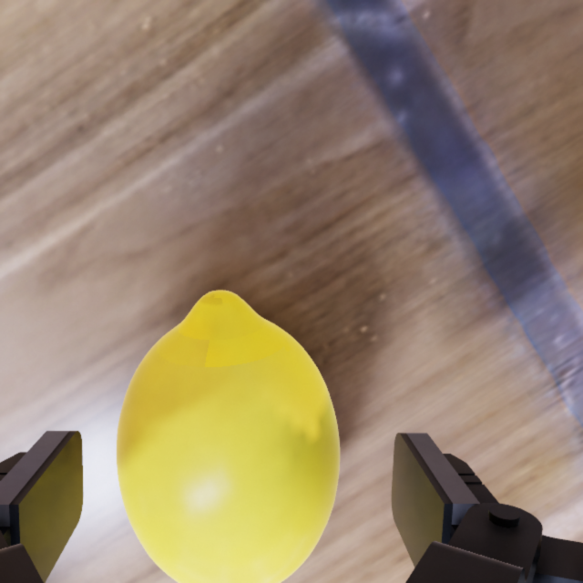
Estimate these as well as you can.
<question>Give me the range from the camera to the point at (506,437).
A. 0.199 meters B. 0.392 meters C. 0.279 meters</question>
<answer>A</answer>
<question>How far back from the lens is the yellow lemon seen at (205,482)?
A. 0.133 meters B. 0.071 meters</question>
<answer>A</answer>
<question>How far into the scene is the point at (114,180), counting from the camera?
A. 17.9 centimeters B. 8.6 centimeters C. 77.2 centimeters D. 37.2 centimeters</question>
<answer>A</answer>
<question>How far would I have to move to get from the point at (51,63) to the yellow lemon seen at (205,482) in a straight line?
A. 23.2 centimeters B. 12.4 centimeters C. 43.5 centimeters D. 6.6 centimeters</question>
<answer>B</answer>
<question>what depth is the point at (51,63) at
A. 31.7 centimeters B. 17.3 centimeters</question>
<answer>B</answer>
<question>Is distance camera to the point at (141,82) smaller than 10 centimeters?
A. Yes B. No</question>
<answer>B</answer>
